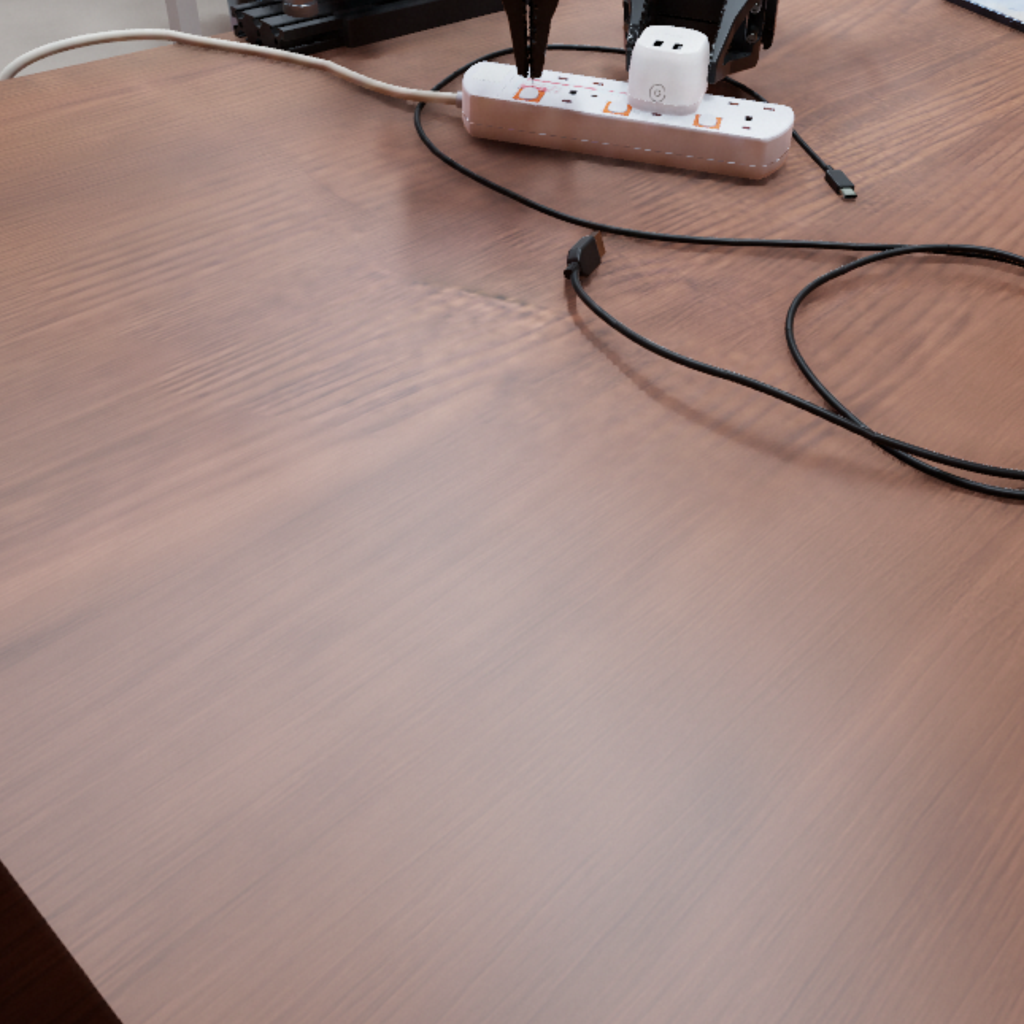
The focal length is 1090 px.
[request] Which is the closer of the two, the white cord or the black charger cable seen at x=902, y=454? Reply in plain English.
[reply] Out of the white cord and the black charger cable seen at x=902, y=454, closest to the camera is the black charger cable.
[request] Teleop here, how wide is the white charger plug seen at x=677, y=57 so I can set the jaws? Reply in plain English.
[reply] Edge to edge, the white charger plug seen at x=677, y=57 spans 4.5 centimetres.
